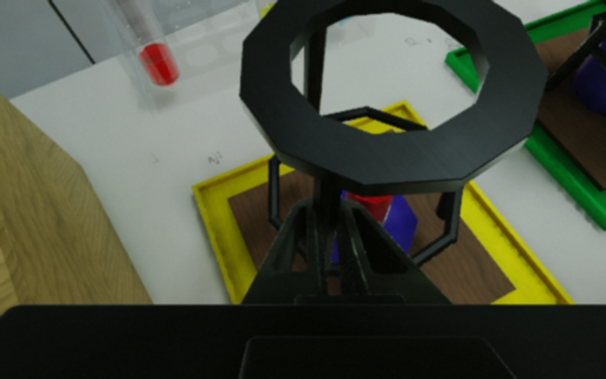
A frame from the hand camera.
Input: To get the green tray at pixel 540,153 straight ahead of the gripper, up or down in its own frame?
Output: down
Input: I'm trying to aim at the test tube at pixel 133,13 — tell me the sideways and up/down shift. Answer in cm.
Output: 13.1 cm left, then 7.5 cm up
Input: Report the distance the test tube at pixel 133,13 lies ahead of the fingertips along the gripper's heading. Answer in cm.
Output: 16.4 cm
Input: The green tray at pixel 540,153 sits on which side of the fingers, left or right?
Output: right
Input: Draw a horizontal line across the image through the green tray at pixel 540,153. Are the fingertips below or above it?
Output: below
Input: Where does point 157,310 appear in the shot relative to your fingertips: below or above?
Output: below
